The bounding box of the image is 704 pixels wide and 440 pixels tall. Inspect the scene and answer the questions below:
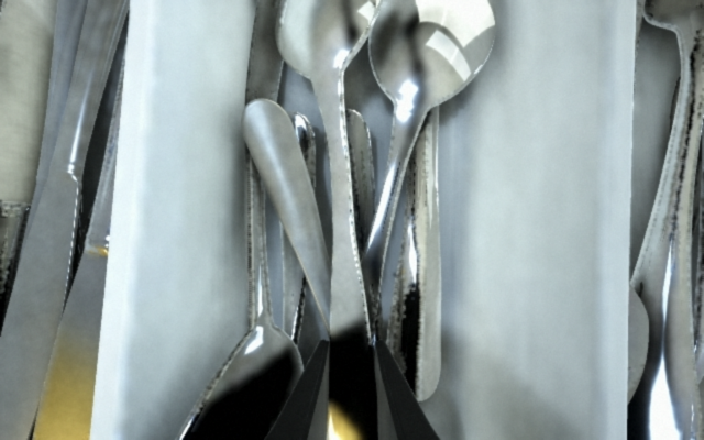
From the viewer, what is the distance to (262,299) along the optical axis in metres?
0.059

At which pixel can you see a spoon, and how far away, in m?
(311, 34), 0.060 m

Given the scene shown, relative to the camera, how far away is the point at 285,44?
0.065 metres

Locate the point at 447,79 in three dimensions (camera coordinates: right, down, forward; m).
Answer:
(0.026, -0.039, 0.061)

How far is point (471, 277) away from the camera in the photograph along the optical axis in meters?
0.074

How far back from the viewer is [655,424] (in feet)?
0.213

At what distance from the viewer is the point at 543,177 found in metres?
0.051

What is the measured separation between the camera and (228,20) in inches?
2.42

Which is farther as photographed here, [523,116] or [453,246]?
[453,246]

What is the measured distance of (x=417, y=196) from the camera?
0.242 feet

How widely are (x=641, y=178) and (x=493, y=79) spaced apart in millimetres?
67

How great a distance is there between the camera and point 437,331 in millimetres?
74

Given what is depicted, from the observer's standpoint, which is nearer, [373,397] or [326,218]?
[373,397]

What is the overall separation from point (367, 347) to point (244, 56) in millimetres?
94

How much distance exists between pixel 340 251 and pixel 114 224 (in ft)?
0.157

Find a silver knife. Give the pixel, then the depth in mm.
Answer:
(40, 328), 71 mm

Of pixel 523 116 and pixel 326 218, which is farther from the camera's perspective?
pixel 326 218

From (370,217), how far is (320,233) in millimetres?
18

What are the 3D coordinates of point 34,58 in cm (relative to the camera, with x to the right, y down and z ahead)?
(-11.0, -5.6, 7.7)
